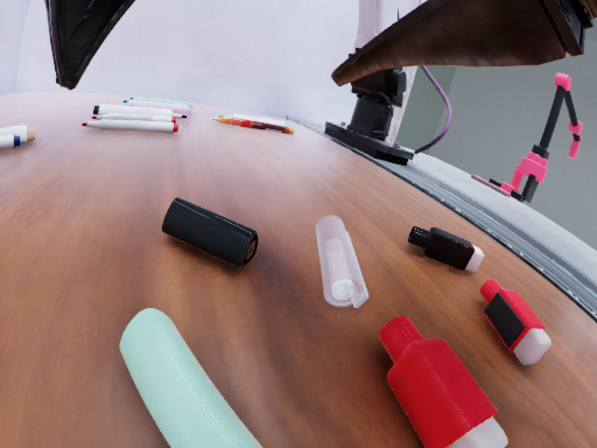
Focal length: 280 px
Checking: how far is the light green marker cap at pixel <189, 410> from my camera right now? Give it in millimetres. About 31 mm
Checking: how far is the white marker at pixel <171, 128> from my camera right now? Give it in millimetres. About 223 mm
Checking: how far is the point at <296, 348> from my camera right now? Give it in millimetres. About 62 mm
Checking: how far is the pen at pixel <280, 130> from my camera right now? Give it in millimetres. About 385 mm
Checking: how far is the point at <106, 176> from my camera right now? Give it in millimetres. About 117 mm
